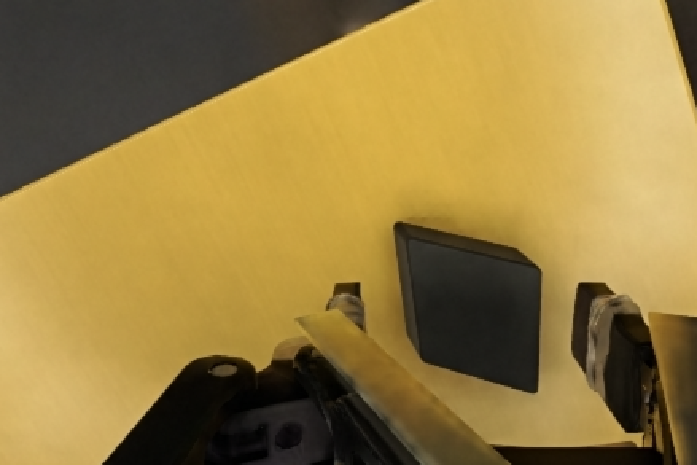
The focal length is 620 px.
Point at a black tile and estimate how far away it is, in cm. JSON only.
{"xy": [490, 304], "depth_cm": 20.5}
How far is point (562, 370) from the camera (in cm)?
23.3
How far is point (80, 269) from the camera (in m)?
0.219
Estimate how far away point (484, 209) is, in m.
0.215
